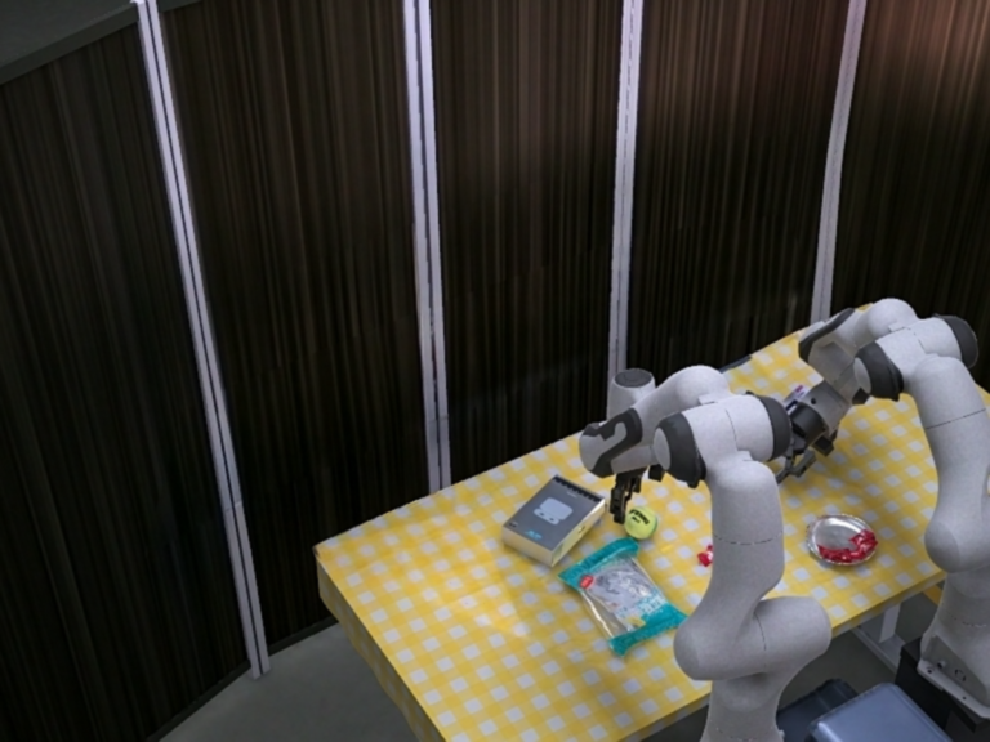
At what distance from the camera does the grey box located at (563, 515) appear? (Unit: m) Answer in a sentence. It's roughly 3.16 metres from the lens.
Tell me the width of the grey box located at (563, 515) in the real world. (Unit: m) Tell me briefly. roughly 0.13 metres
How far off is the grey box located at (563, 515) from the metal plate located at (828, 531)? (Unit: m) Answer in a sentence. I'd say 0.53 metres.
